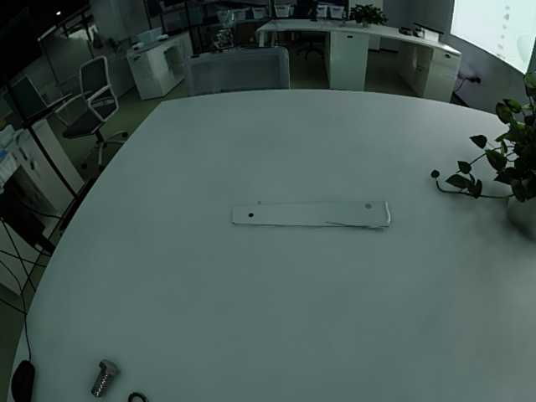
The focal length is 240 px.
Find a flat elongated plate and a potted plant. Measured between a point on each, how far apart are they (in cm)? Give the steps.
Flat elongated plate: at (345, 213), depth ≈ 41.6 cm
Potted plant: at (518, 214), depth ≈ 32.7 cm
Gap across the image ≈ 43.3 cm
Depth gap = 41.6 - 32.7 = 8.9 cm
Distance = √(gap across the image² + depth gap²) = √(43.3² + 8.9²) = 44.2 cm
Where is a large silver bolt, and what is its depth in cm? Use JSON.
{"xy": [99, 386], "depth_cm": 21.4}
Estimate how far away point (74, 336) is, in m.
0.278
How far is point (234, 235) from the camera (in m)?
0.409
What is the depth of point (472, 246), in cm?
33.5
